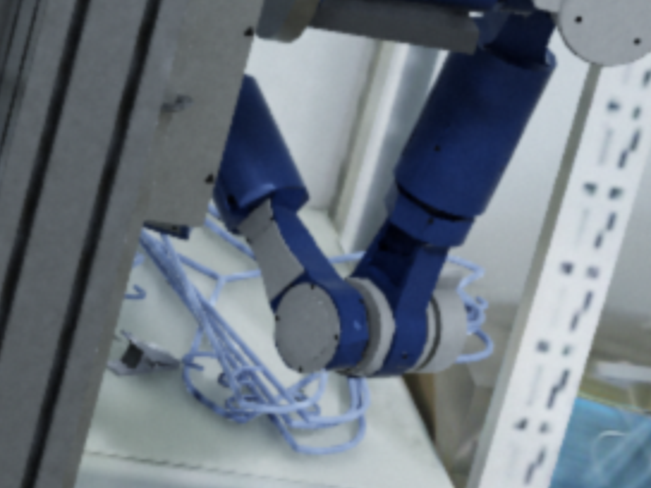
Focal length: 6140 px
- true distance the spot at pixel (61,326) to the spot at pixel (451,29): 0.4 metres
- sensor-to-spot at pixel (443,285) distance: 4.0 metres
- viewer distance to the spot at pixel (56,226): 3.5 metres
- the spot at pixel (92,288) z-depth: 3.5 metres
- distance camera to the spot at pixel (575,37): 3.8 metres
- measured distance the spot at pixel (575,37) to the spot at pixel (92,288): 0.4 metres
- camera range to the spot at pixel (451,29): 3.8 metres
